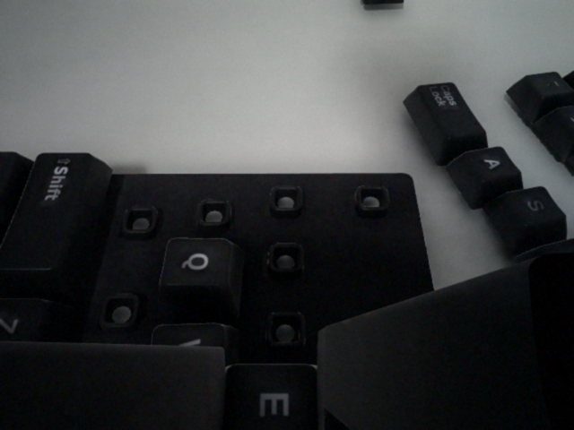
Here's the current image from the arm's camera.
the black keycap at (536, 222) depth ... 5.9 inches
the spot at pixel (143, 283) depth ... 5.2 inches
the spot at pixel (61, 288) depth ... 4.7 inches
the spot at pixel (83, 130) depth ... 7.1 inches
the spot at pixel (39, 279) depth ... 4.7 inches
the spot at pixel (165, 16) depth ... 8.9 inches
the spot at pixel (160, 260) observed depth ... 5.4 inches
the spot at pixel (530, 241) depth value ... 6.0 inches
